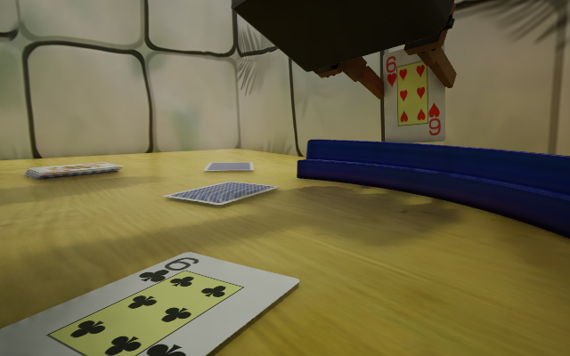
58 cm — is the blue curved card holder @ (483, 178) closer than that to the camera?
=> Yes
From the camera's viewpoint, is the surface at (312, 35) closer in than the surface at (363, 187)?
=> Yes
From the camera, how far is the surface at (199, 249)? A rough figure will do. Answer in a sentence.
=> The depth is 18 cm.
